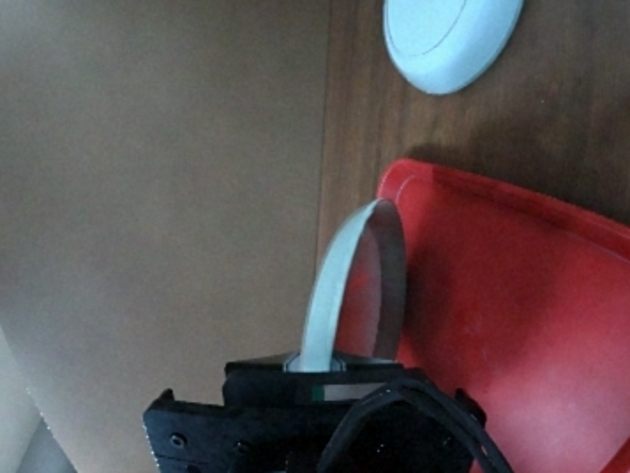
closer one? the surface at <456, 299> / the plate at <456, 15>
the plate at <456, 15>

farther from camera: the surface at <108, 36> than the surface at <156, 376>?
no

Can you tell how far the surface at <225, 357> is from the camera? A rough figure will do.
66 cm

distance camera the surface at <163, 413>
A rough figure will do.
8 cm

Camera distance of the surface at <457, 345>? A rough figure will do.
22 cm

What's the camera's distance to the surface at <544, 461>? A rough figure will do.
12 cm

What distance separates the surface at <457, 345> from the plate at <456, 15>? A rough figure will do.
24 cm

